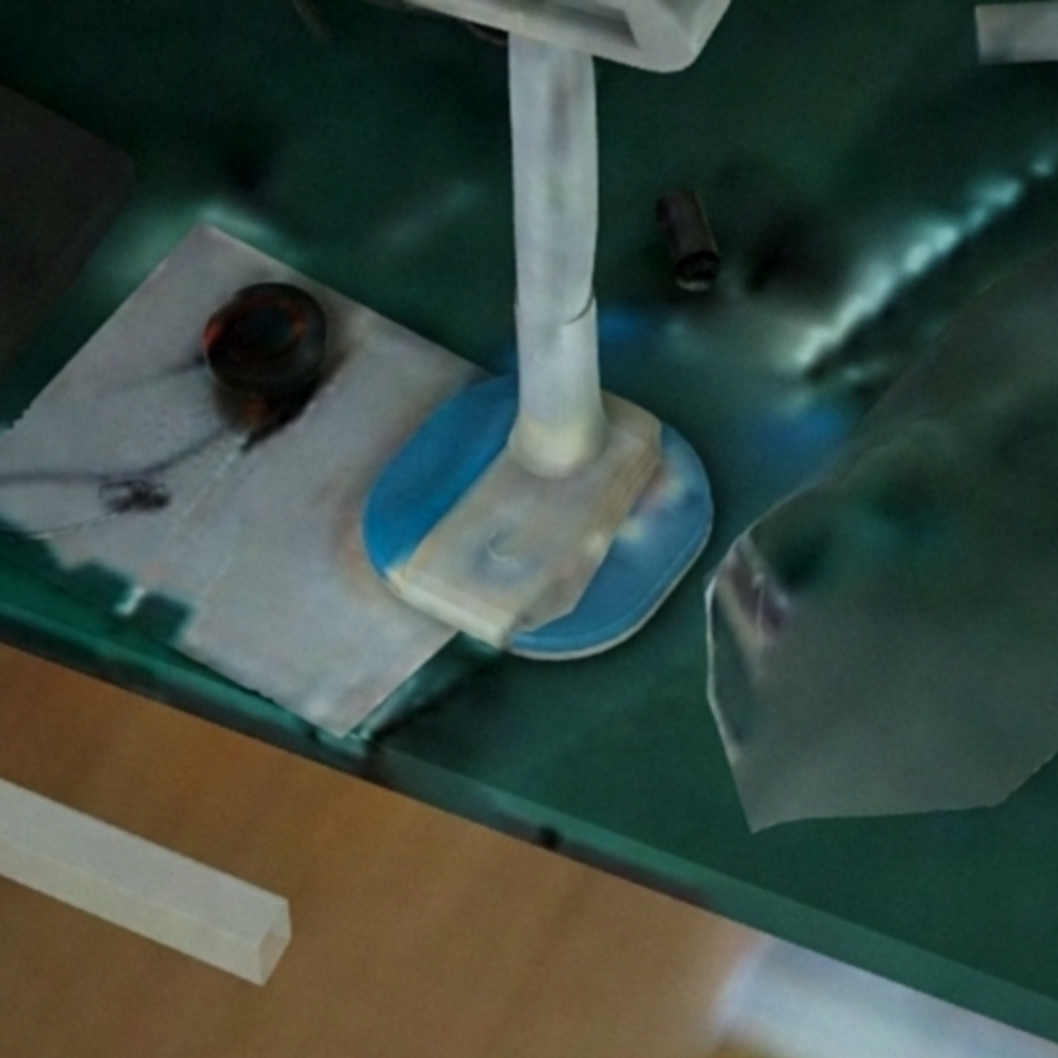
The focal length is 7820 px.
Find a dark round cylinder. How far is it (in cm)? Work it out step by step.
Pixel: (253, 339)
Edge pixels: (204, 339), (328, 339)
Size in pixels = 328 - 204 = 124 px
Actual size ~ 5.8 cm
Depth = focal length * actual size / size in pixels = 7820 * 5.8 / 124 = 365.8 cm
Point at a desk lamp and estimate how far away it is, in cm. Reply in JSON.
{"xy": [491, 517], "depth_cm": 358.2}
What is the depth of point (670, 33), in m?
3.28
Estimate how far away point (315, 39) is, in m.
3.80
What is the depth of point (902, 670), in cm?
350.0
